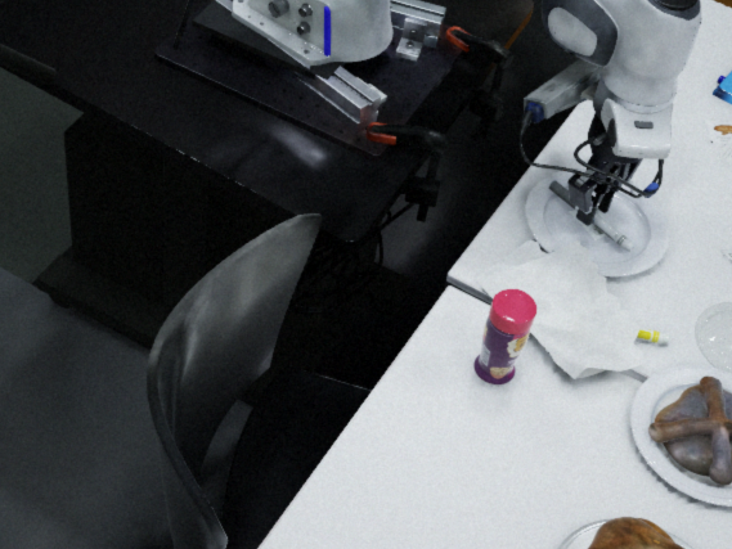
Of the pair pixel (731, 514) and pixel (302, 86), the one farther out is pixel (302, 86).
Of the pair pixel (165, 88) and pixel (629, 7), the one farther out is pixel (165, 88).
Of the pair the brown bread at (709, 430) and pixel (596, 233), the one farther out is pixel (596, 233).
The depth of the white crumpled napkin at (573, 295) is 1.58 m.
